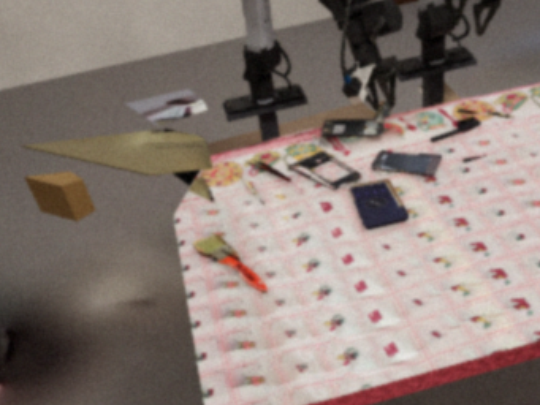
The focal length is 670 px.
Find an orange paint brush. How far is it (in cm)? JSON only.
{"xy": [206, 246], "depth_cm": 133.4}
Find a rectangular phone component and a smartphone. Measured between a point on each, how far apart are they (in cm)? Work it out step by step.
Rectangular phone component: at (434, 160), depth ≈ 147.0 cm
Smartphone: at (384, 208), depth ≈ 135.5 cm
Gap across the image ≈ 17.0 cm
Depth gap = 147.0 − 135.5 = 11.5 cm
Straight-line distance = √(gap across the image² + depth gap²) = √(17.0² + 11.5²) = 20.5 cm
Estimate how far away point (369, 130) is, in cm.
159.1
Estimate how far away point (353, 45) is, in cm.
144.1
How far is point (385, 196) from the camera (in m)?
1.38
